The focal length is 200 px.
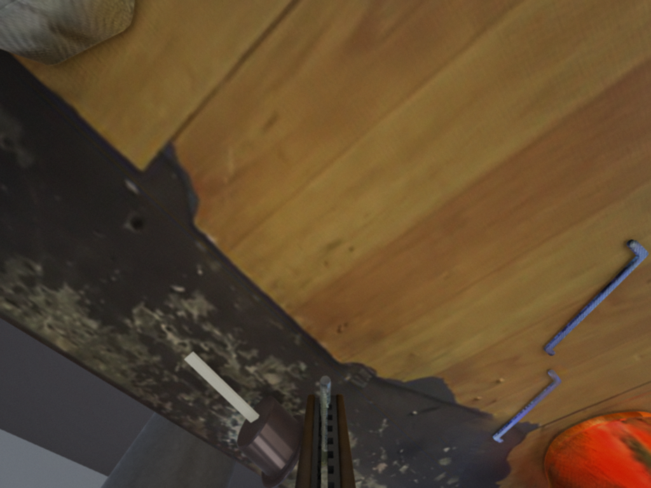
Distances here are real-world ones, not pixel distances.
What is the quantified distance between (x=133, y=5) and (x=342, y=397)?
17.9 centimetres

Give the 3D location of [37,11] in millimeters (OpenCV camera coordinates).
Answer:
(-88, -71, 61)

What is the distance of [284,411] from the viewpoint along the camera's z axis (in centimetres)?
13.5

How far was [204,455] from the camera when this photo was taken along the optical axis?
1.017 feet

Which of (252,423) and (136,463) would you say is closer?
(252,423)

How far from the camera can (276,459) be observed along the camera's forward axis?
4.65 inches

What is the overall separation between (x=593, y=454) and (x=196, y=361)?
0.928 feet

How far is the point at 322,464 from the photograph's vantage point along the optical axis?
0.309ft

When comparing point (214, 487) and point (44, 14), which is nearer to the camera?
point (44, 14)

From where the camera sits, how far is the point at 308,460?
0.237ft

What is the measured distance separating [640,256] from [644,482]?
146 mm

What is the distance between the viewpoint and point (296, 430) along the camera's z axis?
5.17 inches

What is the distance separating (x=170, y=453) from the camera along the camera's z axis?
29.5 cm

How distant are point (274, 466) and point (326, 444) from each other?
0.051m

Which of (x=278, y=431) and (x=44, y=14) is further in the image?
(x=278, y=431)

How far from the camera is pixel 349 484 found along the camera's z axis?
6.7 centimetres

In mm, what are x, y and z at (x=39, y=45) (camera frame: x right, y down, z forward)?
(-101, -70, 71)
